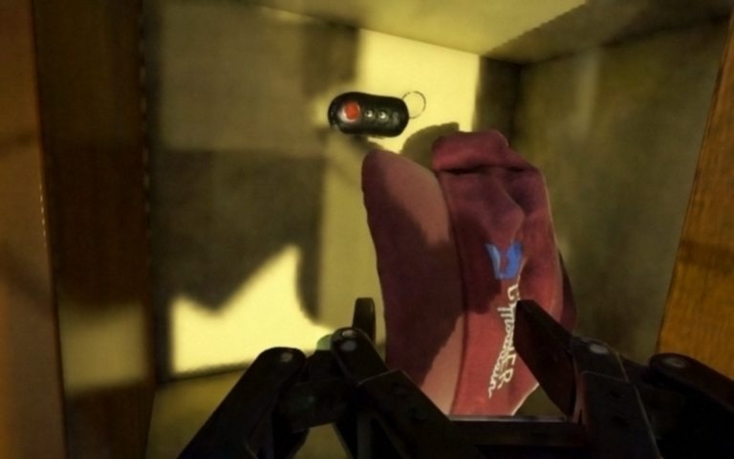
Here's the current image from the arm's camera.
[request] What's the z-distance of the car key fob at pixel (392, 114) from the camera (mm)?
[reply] Approximately 296 millimeters.
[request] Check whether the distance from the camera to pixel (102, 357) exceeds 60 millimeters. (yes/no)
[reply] yes
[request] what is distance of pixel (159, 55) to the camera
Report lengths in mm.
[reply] Roughly 242 millimeters.
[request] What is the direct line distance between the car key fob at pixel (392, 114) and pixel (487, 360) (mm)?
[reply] About 194 millimeters.
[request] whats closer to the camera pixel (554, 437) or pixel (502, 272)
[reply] Going with pixel (554, 437).
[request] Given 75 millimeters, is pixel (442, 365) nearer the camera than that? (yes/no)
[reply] no
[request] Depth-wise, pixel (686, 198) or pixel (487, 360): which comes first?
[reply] The closer one is pixel (487, 360).
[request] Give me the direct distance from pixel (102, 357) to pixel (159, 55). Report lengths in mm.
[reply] The distance is about 203 millimeters.
